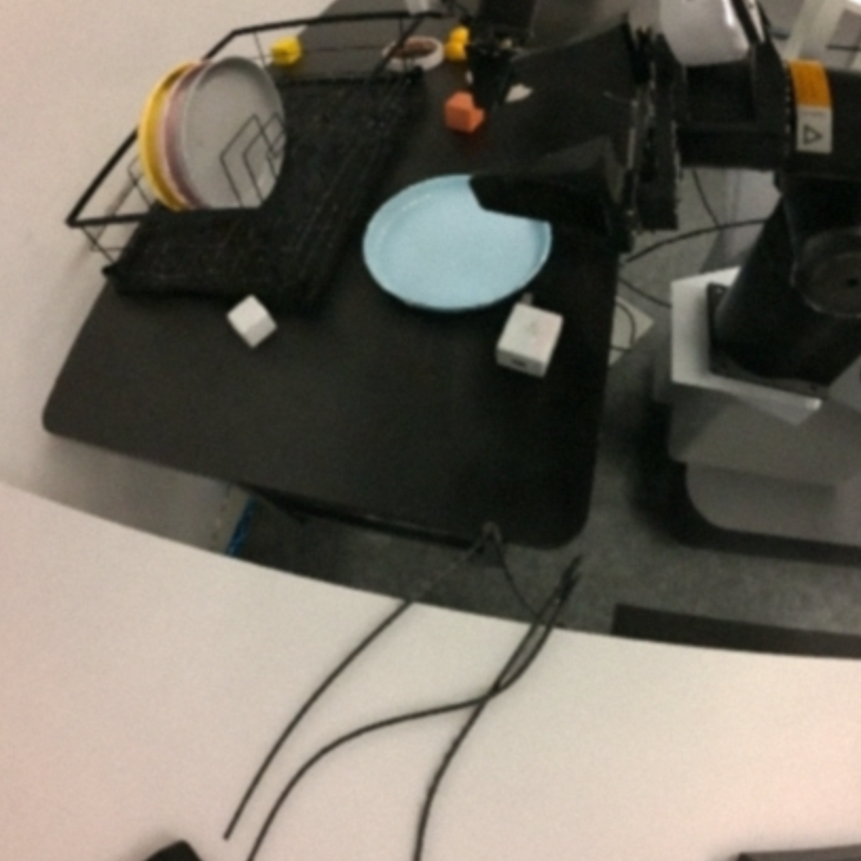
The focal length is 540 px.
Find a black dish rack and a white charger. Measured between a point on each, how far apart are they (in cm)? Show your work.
Black dish rack: pixel (292, 218), depth ≈ 51.4 cm
White charger: pixel (529, 331), depth ≈ 44.3 cm
Difference in the image plane ≈ 29.8 cm
Depth difference = 51.4 - 44.3 = 7.1 cm
Straight-line distance = √(difference in the image plane² + depth difference²) = √(29.8² + 7.1²) = 30.6 cm
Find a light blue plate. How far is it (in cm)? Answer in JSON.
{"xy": [443, 246], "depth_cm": 50.4}
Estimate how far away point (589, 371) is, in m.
0.462
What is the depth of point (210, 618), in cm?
30.6
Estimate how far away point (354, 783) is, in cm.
27.5
